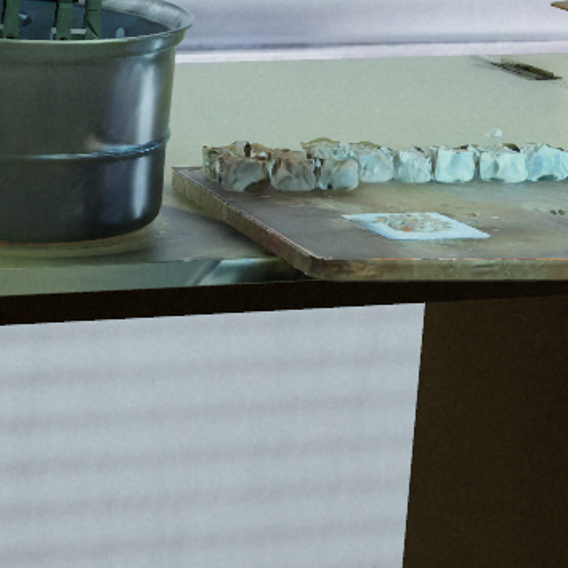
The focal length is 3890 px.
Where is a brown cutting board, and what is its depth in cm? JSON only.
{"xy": [538, 230], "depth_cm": 261.7}
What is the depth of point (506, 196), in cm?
272.4
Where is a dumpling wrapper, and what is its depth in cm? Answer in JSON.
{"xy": [398, 227], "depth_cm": 258.2}
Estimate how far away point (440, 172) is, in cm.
275.7
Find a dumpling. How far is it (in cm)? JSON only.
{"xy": [507, 162], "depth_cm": 276.9}
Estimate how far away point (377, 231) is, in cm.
257.2
